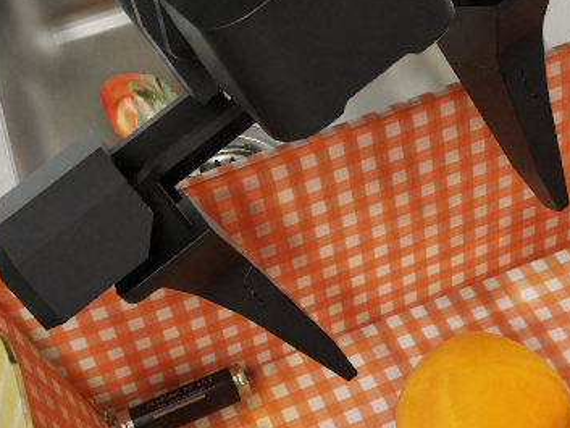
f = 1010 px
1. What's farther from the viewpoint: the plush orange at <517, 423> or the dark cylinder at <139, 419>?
the dark cylinder
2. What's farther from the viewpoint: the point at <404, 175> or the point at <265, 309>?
the point at <404, 175>
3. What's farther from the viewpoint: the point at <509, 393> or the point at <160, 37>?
the point at <509, 393>
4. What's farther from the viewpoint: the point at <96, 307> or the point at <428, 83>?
the point at <428, 83>
